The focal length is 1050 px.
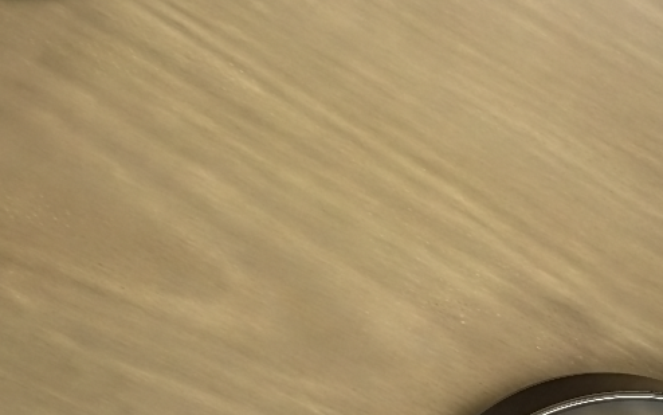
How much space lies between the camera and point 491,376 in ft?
1.204

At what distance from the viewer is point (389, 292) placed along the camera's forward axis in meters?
0.358

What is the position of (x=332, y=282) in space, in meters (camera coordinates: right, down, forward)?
(0.000, 0.026, 0.355)

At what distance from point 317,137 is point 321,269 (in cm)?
4.5

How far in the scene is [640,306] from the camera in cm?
36.7

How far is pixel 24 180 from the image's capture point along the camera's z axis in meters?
0.339

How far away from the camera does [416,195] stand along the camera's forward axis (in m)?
0.352

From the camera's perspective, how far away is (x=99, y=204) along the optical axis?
343 mm

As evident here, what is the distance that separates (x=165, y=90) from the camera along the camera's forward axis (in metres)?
0.338

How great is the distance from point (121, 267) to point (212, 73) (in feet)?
0.236

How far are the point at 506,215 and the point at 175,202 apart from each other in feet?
0.366

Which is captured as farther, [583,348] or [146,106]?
[583,348]

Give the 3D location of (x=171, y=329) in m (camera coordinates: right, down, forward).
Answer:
(-0.055, 0.042, 0.353)

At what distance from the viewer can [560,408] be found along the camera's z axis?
1.100ft

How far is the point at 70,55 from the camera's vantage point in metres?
0.333

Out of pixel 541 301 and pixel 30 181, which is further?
pixel 541 301

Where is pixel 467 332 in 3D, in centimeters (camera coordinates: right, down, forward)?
(4.7, 4.3, 36.3)

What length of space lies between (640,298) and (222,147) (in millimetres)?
153

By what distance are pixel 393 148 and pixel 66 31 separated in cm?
11.3

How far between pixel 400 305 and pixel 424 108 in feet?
0.222
